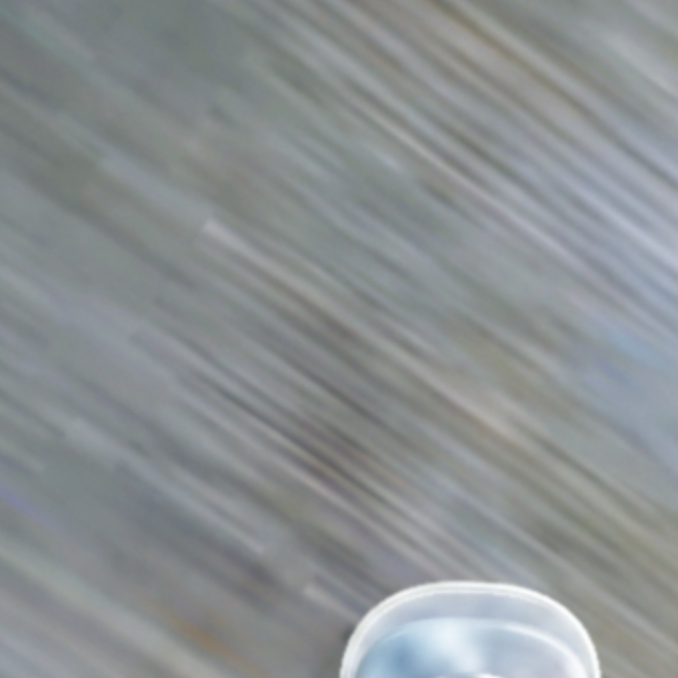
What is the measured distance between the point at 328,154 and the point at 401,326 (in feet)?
0.09

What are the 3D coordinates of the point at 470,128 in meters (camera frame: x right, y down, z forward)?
(0.020, -0.032, 0.258)

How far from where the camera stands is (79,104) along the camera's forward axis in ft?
0.85

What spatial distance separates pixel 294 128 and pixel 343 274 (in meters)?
0.02

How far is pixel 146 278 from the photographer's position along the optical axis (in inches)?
10.34

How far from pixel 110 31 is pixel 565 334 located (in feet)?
0.27

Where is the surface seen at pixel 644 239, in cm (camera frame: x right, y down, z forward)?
(4.7, -1.5, 25.9)

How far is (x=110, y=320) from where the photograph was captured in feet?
0.86

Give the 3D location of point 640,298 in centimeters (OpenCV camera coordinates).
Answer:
(4.7, -0.6, 26.0)

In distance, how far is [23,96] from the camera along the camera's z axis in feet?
0.85

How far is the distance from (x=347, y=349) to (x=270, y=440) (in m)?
0.02

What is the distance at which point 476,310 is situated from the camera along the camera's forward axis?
0.26 m

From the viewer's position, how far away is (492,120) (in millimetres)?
258

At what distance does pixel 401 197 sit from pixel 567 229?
0.03 meters

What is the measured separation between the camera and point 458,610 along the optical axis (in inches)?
5.75

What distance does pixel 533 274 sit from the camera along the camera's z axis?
261 mm

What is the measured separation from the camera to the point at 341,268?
261 mm
